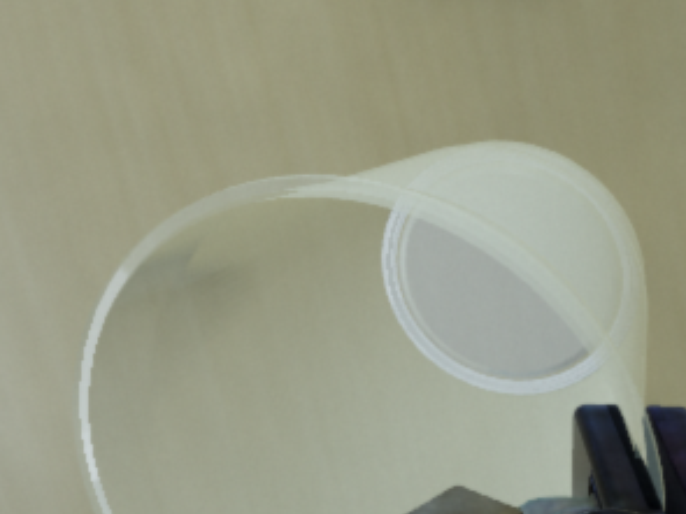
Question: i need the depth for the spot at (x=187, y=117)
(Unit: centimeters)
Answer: The depth is 31.4 centimeters.

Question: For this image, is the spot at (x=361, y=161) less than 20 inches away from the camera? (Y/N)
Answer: Y

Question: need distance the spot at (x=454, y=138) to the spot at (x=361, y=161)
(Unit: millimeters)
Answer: The distance is about 28 millimeters.

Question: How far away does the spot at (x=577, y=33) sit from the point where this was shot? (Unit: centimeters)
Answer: It's about 27.2 centimeters away.

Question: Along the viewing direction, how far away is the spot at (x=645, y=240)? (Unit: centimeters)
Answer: 28.0 centimeters, roughly.

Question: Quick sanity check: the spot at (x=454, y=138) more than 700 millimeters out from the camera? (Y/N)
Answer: N

